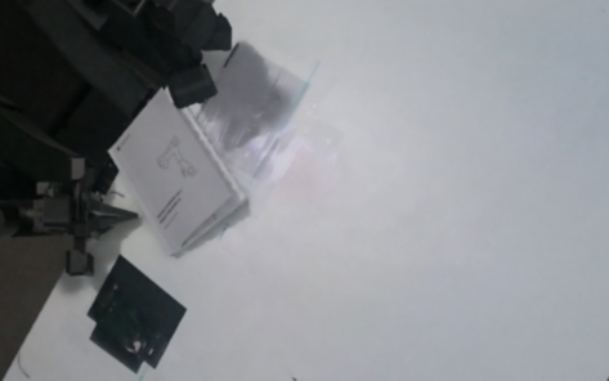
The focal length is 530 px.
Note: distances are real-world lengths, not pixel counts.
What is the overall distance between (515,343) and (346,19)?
0.533 meters

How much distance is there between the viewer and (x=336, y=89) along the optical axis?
2.697ft

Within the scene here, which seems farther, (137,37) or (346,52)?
(137,37)

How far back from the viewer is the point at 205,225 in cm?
83.1

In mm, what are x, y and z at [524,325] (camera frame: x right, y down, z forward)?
(291, 178, 684)

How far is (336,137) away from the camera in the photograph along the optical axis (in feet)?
2.653

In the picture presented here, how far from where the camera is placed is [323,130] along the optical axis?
32.14 inches

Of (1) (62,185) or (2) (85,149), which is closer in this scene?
(1) (62,185)

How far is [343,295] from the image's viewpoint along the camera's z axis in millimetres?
763

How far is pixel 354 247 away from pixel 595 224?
1.061 feet

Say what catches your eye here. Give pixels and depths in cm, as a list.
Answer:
- white book [186, 200]: 82.3 cm

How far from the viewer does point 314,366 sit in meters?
0.757

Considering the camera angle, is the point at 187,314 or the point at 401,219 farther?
the point at 187,314

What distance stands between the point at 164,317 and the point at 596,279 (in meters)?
0.626

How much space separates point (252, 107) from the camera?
0.858m

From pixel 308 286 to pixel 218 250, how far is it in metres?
0.156

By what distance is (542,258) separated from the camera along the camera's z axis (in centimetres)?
69.3

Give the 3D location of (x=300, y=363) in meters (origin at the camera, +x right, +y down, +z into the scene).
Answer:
(-0.005, 0.251, 0.763)
